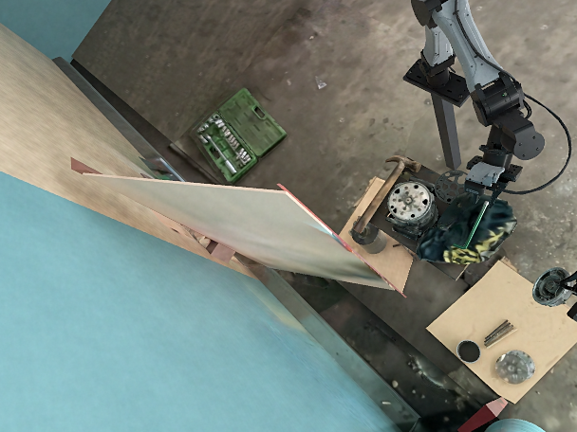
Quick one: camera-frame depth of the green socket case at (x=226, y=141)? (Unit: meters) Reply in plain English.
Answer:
The camera is separated from the green socket case at (x=226, y=141) by 2.27 metres.
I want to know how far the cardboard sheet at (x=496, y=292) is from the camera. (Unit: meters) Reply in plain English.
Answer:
The depth at the cardboard sheet at (x=496, y=292) is 1.49 metres.
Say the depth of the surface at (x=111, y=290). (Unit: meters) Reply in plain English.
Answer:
The estimated depth of the surface at (x=111, y=290) from the camera is 0.78 metres.
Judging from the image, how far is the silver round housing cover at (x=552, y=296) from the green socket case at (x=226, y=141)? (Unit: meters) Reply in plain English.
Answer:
The silver round housing cover at (x=552, y=296) and the green socket case at (x=226, y=141) sit about 1.69 metres from each other.
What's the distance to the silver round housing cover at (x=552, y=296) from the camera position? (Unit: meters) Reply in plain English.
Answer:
Seen from the camera, the silver round housing cover at (x=552, y=296) lies at a depth of 1.08 metres.
